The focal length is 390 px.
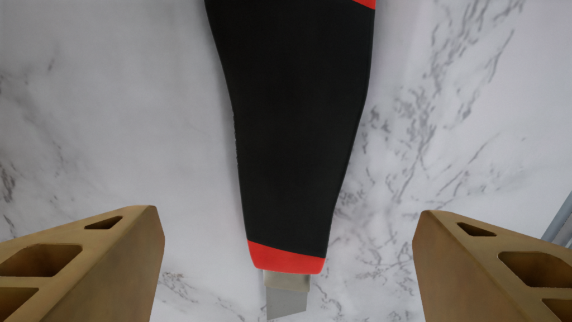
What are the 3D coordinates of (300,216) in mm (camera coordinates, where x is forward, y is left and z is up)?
(126, -5, -18)

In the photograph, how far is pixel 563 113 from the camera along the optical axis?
117mm

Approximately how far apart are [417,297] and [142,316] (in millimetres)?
138

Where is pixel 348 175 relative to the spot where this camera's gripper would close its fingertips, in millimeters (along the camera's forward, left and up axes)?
(45, -22, 9)

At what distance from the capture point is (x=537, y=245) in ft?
0.230

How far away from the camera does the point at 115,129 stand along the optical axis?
0.435ft

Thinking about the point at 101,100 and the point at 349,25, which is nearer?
the point at 349,25

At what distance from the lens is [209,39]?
11.1 centimetres

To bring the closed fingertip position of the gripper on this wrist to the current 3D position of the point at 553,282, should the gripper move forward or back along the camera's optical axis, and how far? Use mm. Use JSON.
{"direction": "back", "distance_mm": 26}

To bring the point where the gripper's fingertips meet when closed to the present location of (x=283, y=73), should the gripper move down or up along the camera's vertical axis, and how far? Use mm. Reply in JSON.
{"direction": "up", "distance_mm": 36}

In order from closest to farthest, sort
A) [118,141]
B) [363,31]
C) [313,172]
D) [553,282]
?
[553,282]
[363,31]
[313,172]
[118,141]

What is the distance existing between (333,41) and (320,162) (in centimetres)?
3.6

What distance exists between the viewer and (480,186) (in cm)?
13.7

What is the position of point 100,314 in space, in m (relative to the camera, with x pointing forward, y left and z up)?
(0.064, 0.031, -0.026)

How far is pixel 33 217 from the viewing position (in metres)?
0.164

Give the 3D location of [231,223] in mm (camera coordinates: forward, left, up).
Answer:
(158, 22, -26)

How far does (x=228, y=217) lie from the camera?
156 millimetres

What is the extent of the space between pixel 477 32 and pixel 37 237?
0.373 ft

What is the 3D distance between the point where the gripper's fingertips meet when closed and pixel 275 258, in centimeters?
5.3

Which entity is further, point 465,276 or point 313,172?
point 313,172

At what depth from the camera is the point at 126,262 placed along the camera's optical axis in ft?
0.242

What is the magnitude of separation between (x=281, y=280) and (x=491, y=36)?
0.371ft

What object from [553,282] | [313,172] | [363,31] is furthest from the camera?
[313,172]

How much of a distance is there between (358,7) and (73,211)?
140 mm

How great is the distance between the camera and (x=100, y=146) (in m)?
0.138

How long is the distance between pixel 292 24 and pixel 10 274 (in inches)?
2.85
